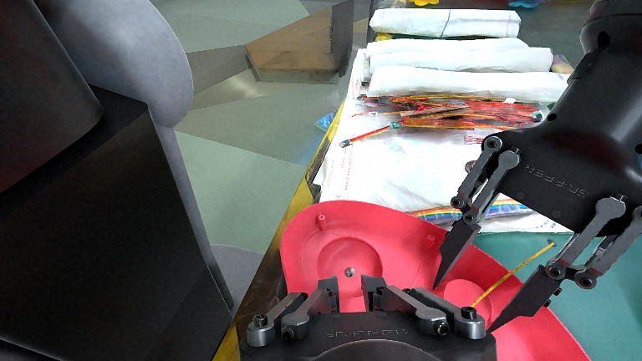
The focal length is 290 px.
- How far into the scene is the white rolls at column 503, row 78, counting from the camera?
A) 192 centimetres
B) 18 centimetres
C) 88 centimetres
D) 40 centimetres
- D) 40 centimetres
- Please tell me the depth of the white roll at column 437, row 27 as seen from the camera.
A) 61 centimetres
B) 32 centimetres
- A) 61 centimetres
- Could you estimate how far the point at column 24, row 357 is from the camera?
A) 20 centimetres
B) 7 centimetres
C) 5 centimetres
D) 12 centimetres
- A) 20 centimetres
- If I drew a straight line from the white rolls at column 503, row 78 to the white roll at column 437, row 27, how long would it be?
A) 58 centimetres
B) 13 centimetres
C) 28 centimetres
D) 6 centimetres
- C) 28 centimetres
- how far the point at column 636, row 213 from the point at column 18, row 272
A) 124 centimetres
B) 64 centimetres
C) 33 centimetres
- C) 33 centimetres
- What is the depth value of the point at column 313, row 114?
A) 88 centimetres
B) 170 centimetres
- B) 170 centimetres
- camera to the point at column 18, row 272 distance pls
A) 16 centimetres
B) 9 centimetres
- A) 16 centimetres
